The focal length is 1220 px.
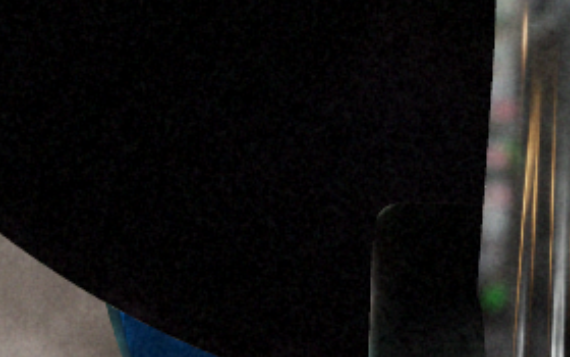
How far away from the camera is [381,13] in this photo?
173 mm

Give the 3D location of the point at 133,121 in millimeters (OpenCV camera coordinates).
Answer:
(-18, -7, 149)

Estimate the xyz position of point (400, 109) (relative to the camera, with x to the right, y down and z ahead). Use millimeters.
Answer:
(16, -10, 170)

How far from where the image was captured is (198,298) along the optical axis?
0.142 meters

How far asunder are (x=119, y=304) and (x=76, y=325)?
141 millimetres

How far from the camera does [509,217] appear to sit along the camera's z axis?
0.067 metres

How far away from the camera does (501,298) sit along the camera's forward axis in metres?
0.068

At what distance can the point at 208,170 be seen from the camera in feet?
0.503

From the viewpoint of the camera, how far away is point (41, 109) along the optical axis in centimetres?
13.9

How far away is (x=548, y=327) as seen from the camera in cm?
6.8

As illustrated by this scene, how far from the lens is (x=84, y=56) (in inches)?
5.78

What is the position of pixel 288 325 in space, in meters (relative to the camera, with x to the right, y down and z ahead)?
(0.000, 0.018, 0.146)

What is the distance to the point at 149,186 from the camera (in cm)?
14.6
